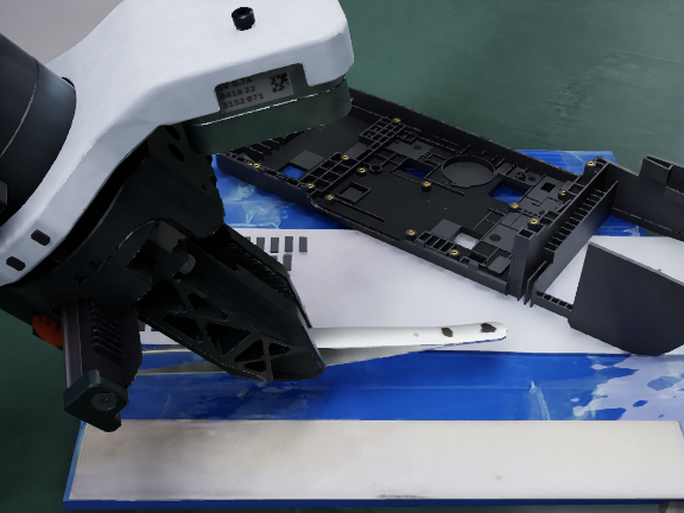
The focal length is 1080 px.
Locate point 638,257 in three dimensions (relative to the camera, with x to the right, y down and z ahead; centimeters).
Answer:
(11.6, 0.0, 41.7)

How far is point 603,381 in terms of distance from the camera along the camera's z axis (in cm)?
36.6

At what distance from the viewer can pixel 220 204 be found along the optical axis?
0.926 feet

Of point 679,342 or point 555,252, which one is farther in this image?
point 555,252

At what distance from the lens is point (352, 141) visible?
18.56 inches

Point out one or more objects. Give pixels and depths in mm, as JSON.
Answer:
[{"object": "cream strip", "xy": [251, 451], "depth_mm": 338}, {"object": "silver metal tweezers", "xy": [362, 346], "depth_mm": 346}, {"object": "black plastic housing", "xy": [621, 299], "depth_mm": 363}]

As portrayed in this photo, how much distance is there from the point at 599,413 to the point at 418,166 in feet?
0.48

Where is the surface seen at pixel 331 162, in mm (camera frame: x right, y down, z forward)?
(-4, -39, 449)

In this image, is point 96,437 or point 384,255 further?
point 384,255

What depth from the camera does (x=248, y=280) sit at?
307mm

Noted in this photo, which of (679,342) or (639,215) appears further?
(639,215)

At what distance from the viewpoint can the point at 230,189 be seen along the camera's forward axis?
0.45 m

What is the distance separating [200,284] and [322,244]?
0.413 feet

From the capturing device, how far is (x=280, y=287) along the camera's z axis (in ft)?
1.10

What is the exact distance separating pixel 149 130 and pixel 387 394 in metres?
0.14

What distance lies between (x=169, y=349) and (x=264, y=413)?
0.131 feet

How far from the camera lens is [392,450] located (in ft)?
1.11

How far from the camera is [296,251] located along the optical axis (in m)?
0.41
